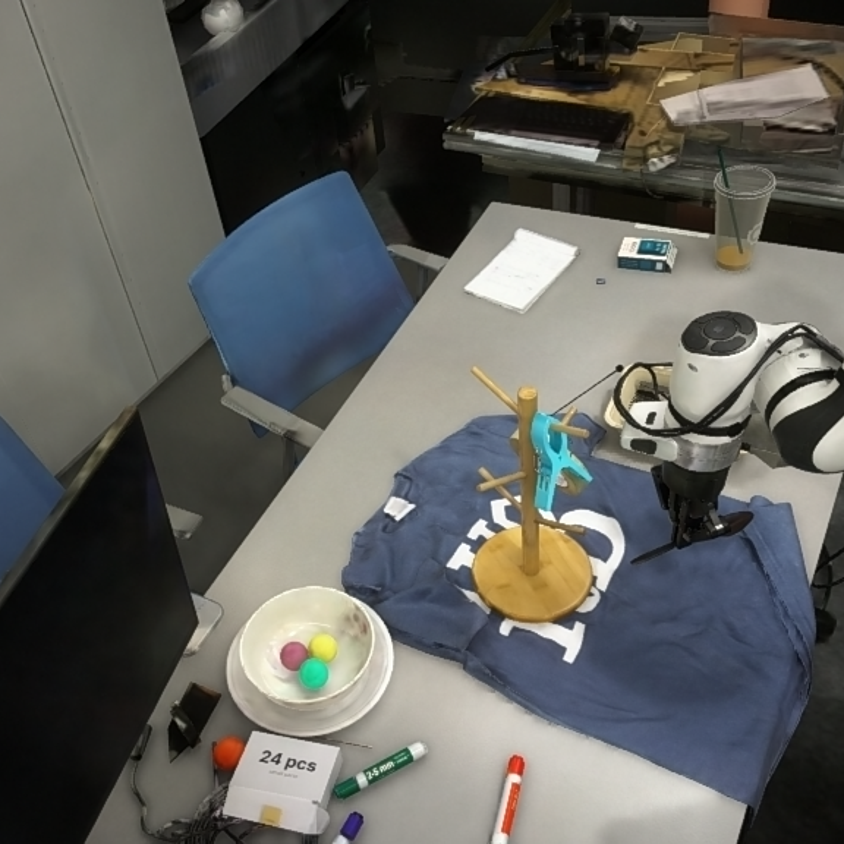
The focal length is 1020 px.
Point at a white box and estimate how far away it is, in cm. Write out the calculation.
Location: (271, 786)
Edges: (273, 826), (293, 738)
Size in the image = sqrt((293 - 273)**2 + (826 - 738)**2) = 90 px
Actual size ~ 10.9 cm
Distance = focal length * actual size / size in the image = 1020 * 10.9 / 90 = 123.5 cm
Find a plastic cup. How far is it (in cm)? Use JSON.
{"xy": [736, 233], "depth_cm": 177.4}
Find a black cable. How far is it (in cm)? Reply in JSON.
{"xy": [211, 809], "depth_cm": 125.6}
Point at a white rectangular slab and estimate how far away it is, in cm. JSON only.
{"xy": [532, 255], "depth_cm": 196.4}
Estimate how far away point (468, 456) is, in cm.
161.7
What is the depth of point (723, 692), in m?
1.257
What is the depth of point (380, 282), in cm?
214.7
